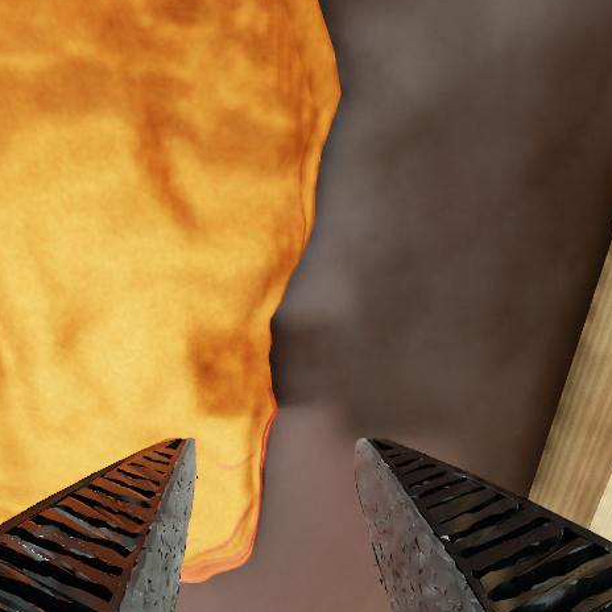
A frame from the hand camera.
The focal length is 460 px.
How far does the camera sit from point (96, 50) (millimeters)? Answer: 91 mm
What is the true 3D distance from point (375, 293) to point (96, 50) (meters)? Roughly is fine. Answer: 0.09 m
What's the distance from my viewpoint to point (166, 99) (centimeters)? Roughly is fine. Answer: 10 cm
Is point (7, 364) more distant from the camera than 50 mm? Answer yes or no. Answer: yes
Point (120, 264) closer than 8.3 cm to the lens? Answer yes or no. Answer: no
